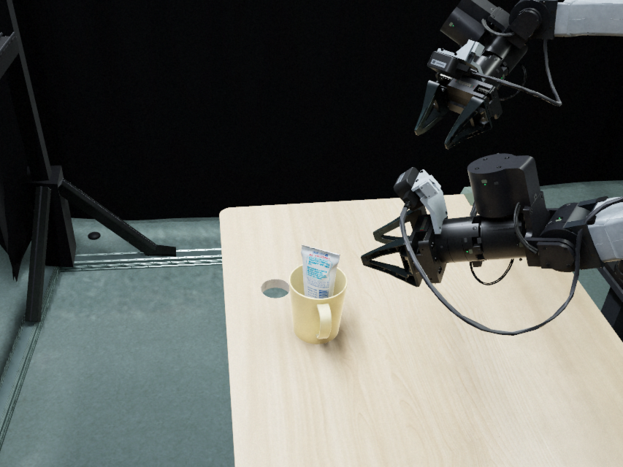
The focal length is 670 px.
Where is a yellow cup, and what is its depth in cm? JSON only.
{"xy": [315, 328], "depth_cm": 101.1}
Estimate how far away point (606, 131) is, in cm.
246.9
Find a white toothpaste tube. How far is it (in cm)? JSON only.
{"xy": [317, 271], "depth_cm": 98.2}
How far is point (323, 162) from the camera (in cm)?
234.3
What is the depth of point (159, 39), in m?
2.07
